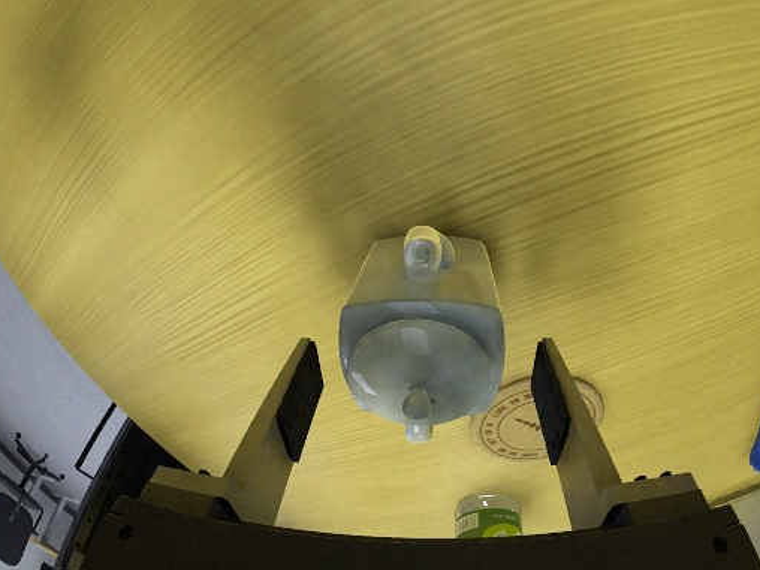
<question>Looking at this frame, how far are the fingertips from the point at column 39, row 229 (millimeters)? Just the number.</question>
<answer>297</answer>
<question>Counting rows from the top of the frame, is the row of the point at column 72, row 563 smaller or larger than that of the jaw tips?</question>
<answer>Larger</answer>
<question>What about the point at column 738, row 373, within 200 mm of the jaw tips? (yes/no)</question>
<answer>No</answer>
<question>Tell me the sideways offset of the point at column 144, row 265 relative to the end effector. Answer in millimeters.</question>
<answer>179 left</answer>
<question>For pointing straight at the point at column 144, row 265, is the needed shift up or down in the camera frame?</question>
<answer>up</answer>
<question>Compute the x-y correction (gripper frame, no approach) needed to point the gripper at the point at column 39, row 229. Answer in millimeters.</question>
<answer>284 left; 64 up</answer>
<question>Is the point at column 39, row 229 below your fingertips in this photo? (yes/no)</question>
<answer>No</answer>
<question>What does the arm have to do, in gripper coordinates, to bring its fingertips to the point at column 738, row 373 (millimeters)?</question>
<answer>242 right; 66 down; 65 forward</answer>
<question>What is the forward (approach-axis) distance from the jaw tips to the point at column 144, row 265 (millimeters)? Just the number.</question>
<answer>60</answer>
